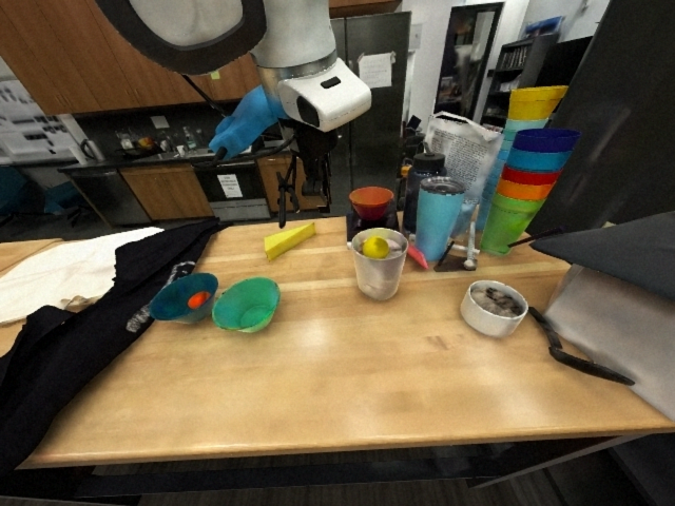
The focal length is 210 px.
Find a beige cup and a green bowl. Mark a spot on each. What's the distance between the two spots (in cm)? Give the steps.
Beige cup: at (384, 285), depth ≈ 39.4 cm
Green bowl: at (231, 311), depth ≈ 41.1 cm
Offset across the image ≈ 29.9 cm
Depth offset = 41.1 - 39.4 = 1.7 cm
Distance = √(offset across the image² + depth offset²) = √(29.9² + 1.7²) = 29.9 cm
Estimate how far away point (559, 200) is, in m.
0.69
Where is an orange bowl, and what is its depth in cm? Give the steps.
Location: (375, 197)
Opposite edges: (349, 196), (393, 196)
Size in the image = 393 - 349 = 44 px
True size ≈ 12.2 cm
Depth = focal length · true size / size in the image = 210 · 12.2 / 44 = 58.2 cm
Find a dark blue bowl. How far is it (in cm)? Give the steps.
Location: (169, 296)
Opposite edges: (153, 298), (214, 298)
Size in the image = 214 - 153 = 61 px
True size ≈ 12.1 cm
Depth = focal length · true size / size in the image = 210 · 12.1 / 61 = 41.7 cm
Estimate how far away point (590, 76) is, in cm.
56.9
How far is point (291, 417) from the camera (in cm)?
29.0
